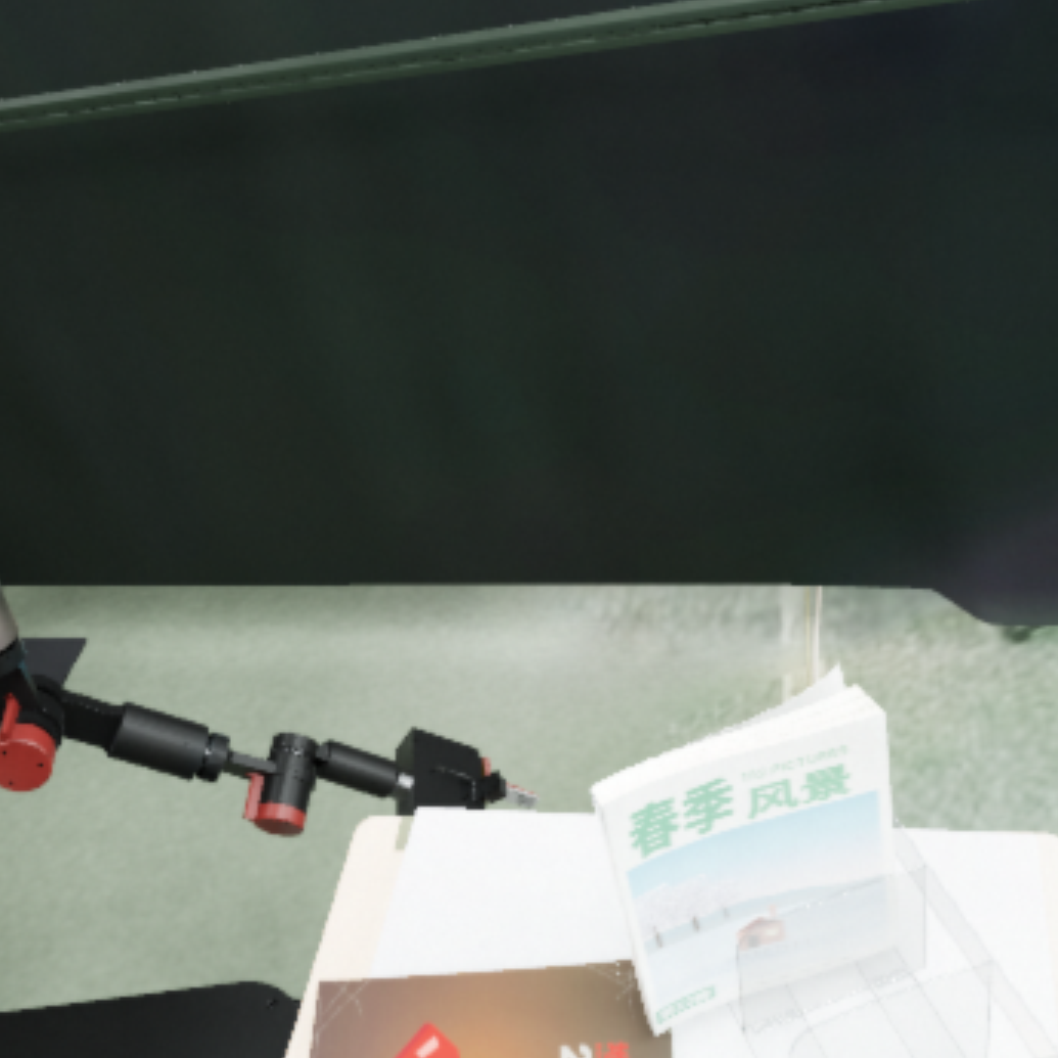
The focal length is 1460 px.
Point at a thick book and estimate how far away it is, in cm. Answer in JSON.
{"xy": [719, 823], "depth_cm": 93.6}
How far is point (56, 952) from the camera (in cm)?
211.3
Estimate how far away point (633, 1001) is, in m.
1.07
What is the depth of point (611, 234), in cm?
183.7
